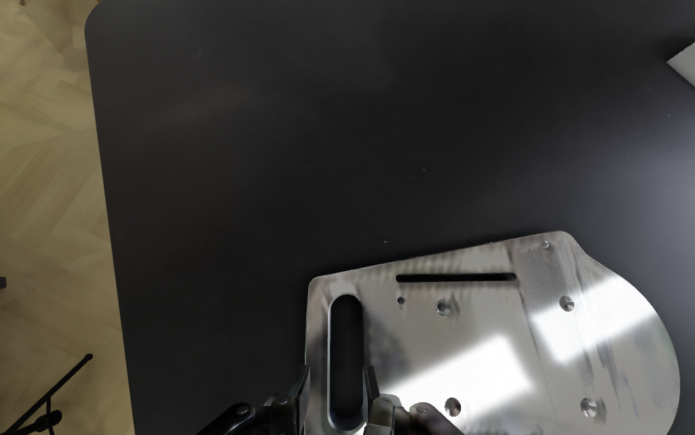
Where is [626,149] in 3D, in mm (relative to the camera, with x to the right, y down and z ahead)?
(283, -69, 267)

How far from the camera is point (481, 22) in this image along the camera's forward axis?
303 millimetres

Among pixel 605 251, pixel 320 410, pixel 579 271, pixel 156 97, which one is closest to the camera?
pixel 320 410

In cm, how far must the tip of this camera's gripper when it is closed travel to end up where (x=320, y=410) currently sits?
2.7

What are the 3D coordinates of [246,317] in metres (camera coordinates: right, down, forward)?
(-0.083, 0.081, 0.215)

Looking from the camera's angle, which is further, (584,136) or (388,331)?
(584,136)

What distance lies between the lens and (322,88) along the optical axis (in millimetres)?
274

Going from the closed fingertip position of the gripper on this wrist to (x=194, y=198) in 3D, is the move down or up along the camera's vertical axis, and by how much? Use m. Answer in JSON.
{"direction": "up", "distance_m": 0.128}

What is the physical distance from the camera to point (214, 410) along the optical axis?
198 mm

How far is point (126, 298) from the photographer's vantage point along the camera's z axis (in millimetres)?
216

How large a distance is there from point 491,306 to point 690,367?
178 millimetres

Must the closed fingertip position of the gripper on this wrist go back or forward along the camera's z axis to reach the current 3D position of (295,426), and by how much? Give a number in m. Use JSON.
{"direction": "back", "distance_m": 0.068}

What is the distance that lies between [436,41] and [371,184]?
189 mm

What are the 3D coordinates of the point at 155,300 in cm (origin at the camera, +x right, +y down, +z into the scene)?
(-15.7, 6.8, 21.6)

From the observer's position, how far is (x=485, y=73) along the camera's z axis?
28.5 cm

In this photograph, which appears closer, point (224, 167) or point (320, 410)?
point (320, 410)

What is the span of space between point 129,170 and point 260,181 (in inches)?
4.78

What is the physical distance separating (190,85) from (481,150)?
0.30 meters

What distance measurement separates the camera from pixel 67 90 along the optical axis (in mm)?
1086

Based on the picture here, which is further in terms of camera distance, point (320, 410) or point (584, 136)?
point (584, 136)

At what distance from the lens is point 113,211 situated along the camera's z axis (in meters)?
0.23

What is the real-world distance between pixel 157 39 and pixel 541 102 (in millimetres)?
414

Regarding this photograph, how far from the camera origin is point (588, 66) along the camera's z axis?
11.49 inches

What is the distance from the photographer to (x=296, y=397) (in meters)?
0.14

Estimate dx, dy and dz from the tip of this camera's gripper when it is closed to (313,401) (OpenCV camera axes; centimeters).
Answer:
(-1.6, 1.8, 0.5)

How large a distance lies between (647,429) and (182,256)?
1.229 feet

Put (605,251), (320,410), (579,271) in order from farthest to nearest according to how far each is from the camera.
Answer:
(605,251) > (579,271) > (320,410)
